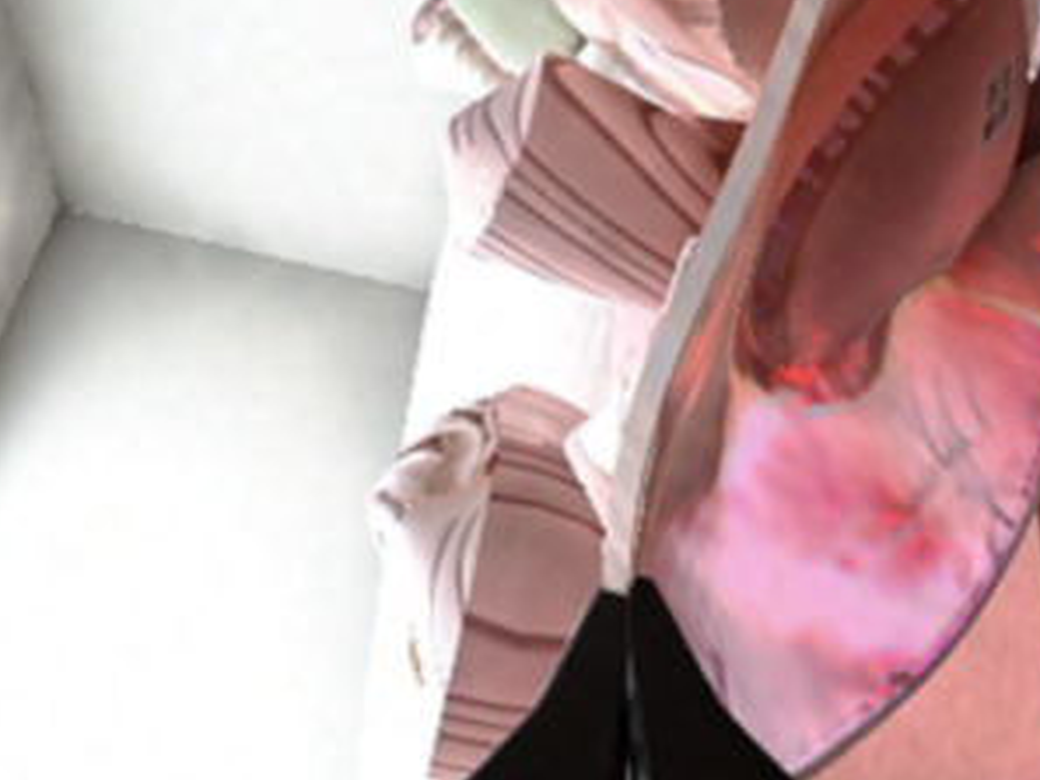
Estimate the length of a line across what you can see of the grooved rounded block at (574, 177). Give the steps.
Real size ≈ 16.0 cm
Opposite edges: (525, 276), (621, 84)
Size in the image = √((621 − 525)² + (276 − 84)²) = 215 px
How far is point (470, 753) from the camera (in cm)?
51.0
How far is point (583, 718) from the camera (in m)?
0.070
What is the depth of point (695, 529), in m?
0.155
